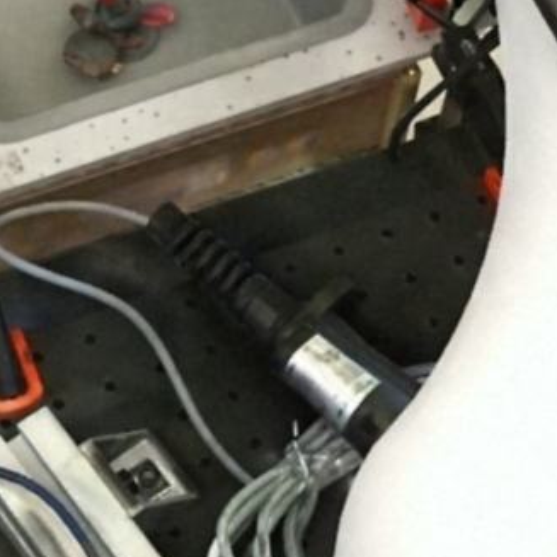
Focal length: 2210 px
By my estimate, the grey cable @ (314, 448) is 98 cm from the camera.
In camera coordinates, the grey mouse toy @ (113, 22) has a depth of 134 cm.
The estimated depth of the surface at (50, 63) from the camera is 134 cm.
The estimated distance from the surface at (50, 63) to the grey cable @ (314, 448) is 44 cm.
From the viewpoint of this photo, the surface at (501, 241) is 56 cm away.
From where the picture was taken, the black cylindrical handle @ (324, 343) is about 98 cm away.
Taking depth into account, the black cylindrical handle @ (324, 343) and the grey mouse toy @ (113, 22) are 42 cm apart.
The 3D distance between the surface at (501, 241) and the surface at (58, 38) comes to 83 cm.
